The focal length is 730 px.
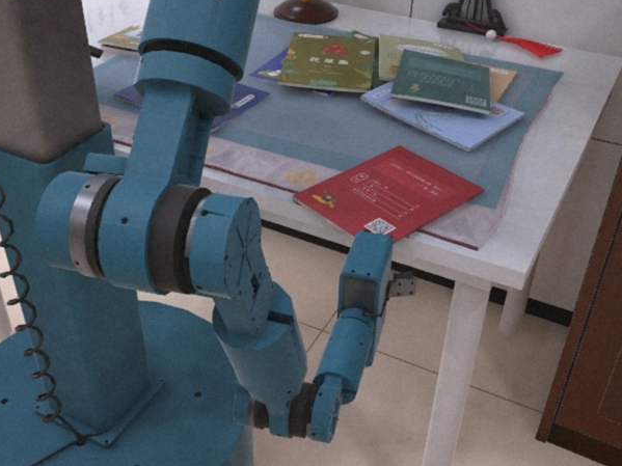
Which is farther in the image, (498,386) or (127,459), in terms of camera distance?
(498,386)

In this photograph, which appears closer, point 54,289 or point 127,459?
point 54,289

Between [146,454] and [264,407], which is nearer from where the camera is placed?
[264,407]

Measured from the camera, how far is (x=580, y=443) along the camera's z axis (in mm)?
1613

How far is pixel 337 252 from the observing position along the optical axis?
2.20 m

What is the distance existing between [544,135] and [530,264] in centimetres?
36.6

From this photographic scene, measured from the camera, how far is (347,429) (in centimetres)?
167.1

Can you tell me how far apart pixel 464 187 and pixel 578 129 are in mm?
309

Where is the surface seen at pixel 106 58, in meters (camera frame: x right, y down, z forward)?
(-0.415, -0.354, 1.476)

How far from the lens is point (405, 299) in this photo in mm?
2037

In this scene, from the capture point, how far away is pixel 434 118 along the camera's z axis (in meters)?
1.25

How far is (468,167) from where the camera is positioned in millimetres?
1152

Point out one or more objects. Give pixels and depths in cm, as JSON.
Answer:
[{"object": "teal book", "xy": [447, 88], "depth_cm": 129.7}, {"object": "olive green book", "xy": [316, 59], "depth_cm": 141.2}, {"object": "black fan stand", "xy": [459, 21], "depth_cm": 161.9}, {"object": "red book", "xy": [405, 192], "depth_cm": 107.8}, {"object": "yellow globe", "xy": [322, 15], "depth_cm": 165.3}]

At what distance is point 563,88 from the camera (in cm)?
139.8

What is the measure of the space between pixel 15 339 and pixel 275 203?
730mm

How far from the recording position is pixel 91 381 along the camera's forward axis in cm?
120.7

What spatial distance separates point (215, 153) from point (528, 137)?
0.52 meters

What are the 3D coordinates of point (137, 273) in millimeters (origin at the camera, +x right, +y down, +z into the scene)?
(-119, 28, 501)
